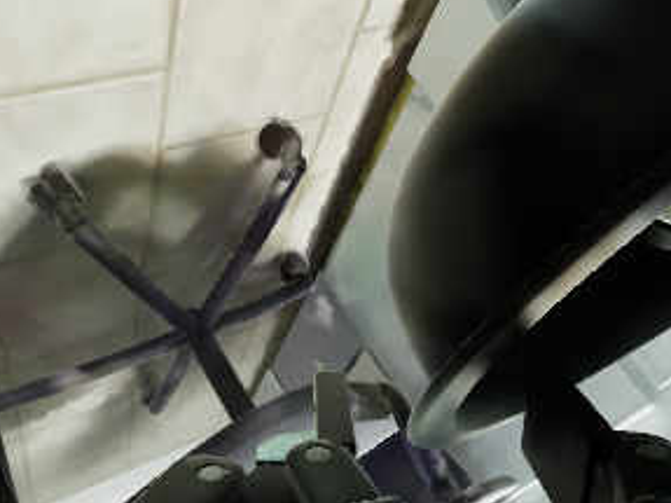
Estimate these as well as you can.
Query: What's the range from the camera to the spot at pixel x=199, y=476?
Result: ~4.4 in.
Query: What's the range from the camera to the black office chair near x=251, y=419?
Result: ~31.4 in.
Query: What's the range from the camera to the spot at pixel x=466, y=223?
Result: ~5.5 in.
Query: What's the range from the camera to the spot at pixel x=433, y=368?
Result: ~6.5 in.
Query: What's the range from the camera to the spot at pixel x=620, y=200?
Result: ~4.2 in.
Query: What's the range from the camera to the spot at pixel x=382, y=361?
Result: ~55.2 in.
